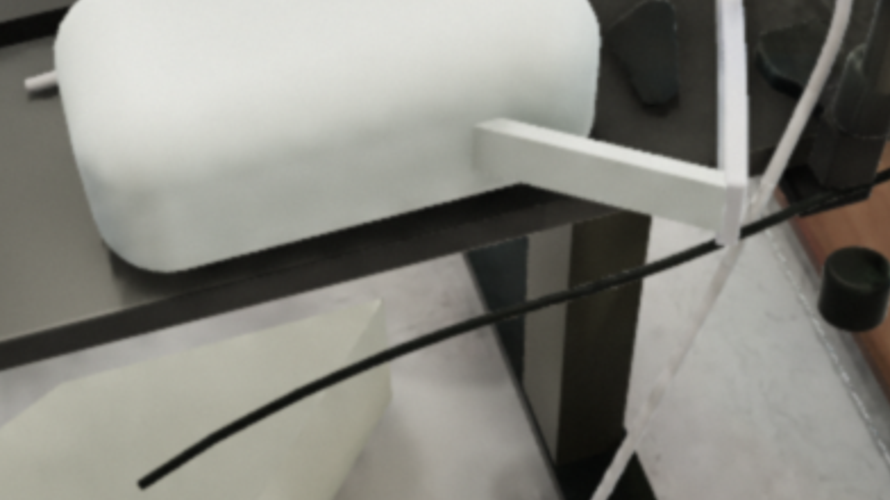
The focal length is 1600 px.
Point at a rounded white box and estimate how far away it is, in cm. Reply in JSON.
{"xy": [264, 153], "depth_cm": 48.0}
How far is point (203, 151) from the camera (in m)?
0.474
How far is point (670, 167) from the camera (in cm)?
48.2
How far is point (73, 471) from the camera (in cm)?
114.9
